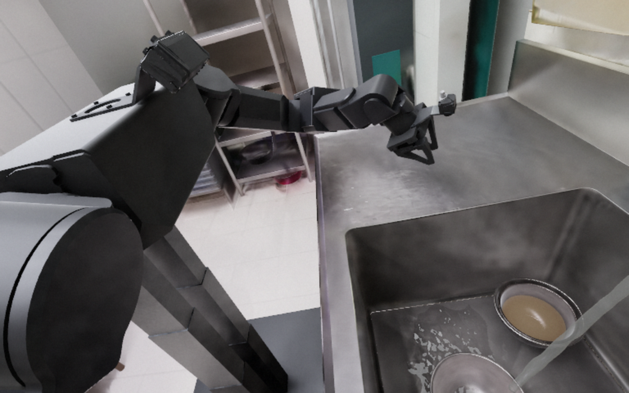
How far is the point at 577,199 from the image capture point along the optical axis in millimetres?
596

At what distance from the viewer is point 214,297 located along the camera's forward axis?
604 millimetres

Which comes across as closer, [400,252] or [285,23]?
[400,252]

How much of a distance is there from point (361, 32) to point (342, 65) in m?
0.47

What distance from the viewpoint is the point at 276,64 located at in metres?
1.74

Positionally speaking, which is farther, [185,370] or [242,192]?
[242,192]

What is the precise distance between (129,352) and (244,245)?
80.7 centimetres

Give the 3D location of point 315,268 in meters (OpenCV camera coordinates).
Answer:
(0.007, 0.407, 1.604)

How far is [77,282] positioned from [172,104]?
0.25 meters

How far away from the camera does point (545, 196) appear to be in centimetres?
59.1

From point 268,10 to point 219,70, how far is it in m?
1.87

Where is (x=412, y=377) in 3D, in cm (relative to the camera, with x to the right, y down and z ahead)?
(23.3, 43.2, 67.2)

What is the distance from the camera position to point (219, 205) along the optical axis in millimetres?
2186

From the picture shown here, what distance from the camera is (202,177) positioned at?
2022mm

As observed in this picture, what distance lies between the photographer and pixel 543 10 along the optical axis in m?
0.67

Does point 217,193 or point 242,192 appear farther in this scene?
point 242,192

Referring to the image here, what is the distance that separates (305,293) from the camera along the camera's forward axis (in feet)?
4.89
